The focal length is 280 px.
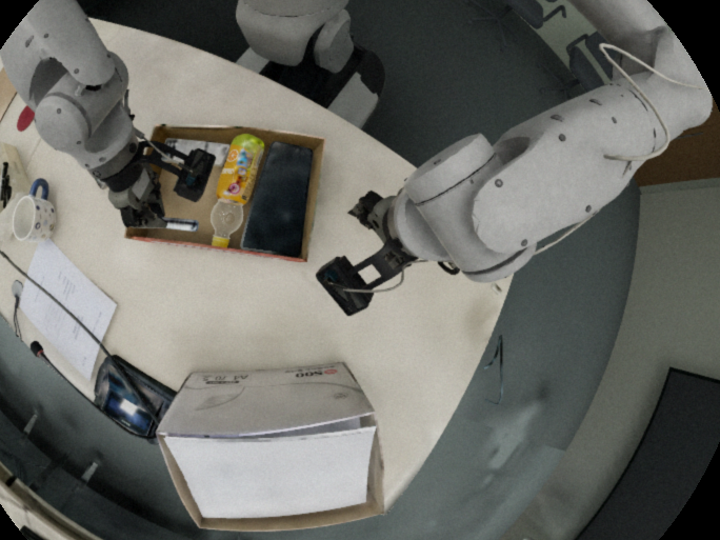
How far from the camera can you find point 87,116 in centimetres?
14.5

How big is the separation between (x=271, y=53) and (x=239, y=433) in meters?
0.734

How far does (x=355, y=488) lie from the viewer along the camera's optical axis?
37.9 cm

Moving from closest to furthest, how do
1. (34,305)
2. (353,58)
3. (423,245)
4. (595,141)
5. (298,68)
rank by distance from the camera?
1. (595,141)
2. (423,245)
3. (34,305)
4. (298,68)
5. (353,58)

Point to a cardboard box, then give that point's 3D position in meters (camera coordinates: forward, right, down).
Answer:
(216, 405), at (0.368, -0.223, 0.213)

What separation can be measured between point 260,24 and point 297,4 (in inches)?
3.81

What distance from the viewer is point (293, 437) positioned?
1.051 ft

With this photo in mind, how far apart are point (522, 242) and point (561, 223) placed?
0.115ft

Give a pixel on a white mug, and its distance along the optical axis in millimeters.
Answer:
(30, 207), 308 millimeters

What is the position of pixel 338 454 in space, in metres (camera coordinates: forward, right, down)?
(0.348, -0.028, 0.265)

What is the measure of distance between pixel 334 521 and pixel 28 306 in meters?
0.832

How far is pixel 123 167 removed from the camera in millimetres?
237

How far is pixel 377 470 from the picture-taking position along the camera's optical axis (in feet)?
1.281

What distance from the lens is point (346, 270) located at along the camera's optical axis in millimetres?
320

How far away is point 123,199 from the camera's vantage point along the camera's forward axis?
260 millimetres

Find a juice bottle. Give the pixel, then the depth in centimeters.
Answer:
(245, 171), 44.8 centimeters

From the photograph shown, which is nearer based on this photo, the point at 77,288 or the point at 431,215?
the point at 431,215

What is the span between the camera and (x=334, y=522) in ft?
1.154

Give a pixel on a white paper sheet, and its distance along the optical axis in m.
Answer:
(46,253), 0.357 m

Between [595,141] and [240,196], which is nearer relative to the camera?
[595,141]

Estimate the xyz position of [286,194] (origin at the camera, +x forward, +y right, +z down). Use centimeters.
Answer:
(48.6, -13.0, -13.7)
